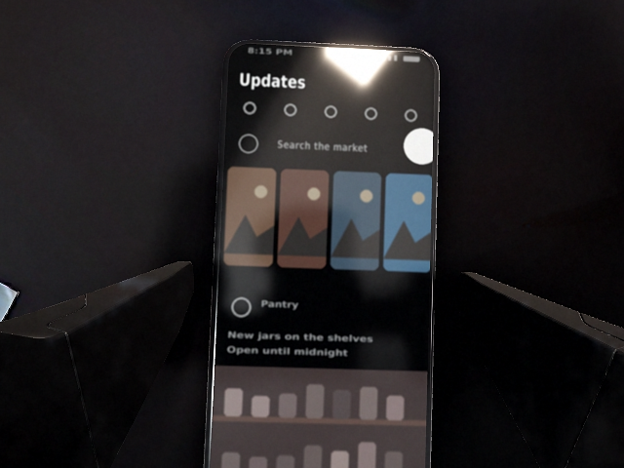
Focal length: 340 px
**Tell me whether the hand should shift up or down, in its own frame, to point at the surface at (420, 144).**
up

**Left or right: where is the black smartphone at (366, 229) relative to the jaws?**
right

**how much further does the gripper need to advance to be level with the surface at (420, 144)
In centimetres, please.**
1.9

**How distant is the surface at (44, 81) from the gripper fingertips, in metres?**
0.124

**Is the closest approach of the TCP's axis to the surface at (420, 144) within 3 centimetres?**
No.

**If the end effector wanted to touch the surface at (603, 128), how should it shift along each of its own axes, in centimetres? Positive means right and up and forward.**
10.4, 4.7, 3.2

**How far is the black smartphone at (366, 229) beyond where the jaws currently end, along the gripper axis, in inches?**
0.3

